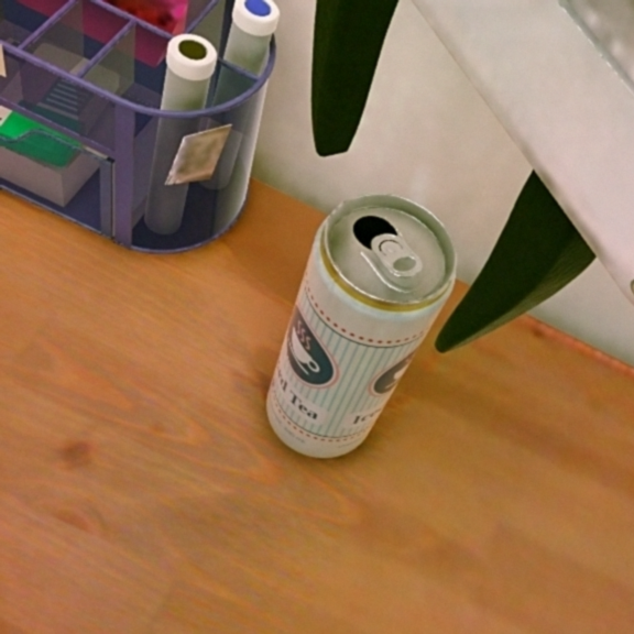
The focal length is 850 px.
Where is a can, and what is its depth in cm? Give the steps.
Location: (331, 336)
Endpoints: (293, 307), (419, 345)
Size in pixels = √((419 - 293)² + (345 - 307)²) = 132 px
Actual size ≈ 5.4 cm
Depth = focal length · actual size / size in pixels = 850 · 5.4 / 132 = 34.8 cm
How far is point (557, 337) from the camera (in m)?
0.513
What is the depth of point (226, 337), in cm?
44.7
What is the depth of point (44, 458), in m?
0.387
